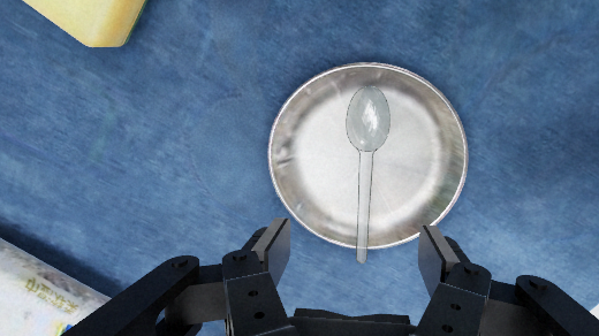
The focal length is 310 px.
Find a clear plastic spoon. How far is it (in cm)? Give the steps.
Position in the image: (368, 111)
Opposite edges: (368, 85), (368, 241)
Size in the image = 241 - 85 = 156 px
Physical size ≈ 11.5 cm
Depth = focal length · physical size / size in the image = 310 · 11.5 / 156 = 22.9 cm
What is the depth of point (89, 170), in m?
0.251
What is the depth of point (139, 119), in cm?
23.2
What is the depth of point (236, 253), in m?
0.108
